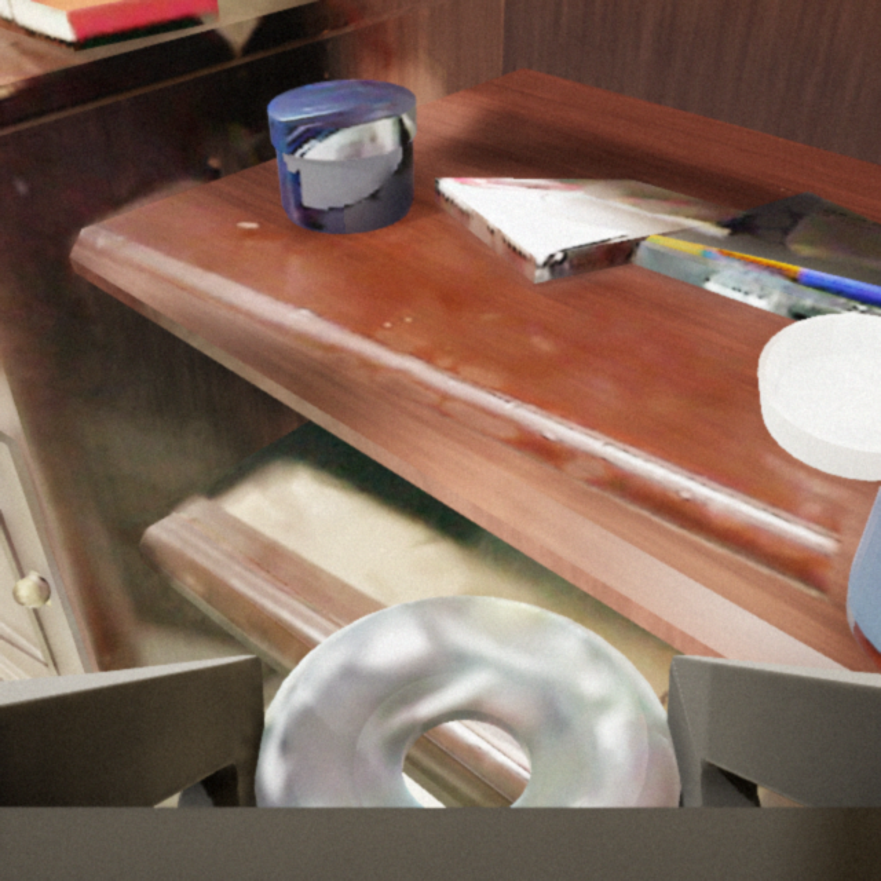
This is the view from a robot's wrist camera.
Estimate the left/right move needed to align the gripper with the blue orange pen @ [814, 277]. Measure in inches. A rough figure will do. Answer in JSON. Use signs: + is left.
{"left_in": -6}
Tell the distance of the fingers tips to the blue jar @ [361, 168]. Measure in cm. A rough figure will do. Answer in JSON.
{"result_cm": 41}
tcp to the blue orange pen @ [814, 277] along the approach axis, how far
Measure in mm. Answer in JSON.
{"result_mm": 337}
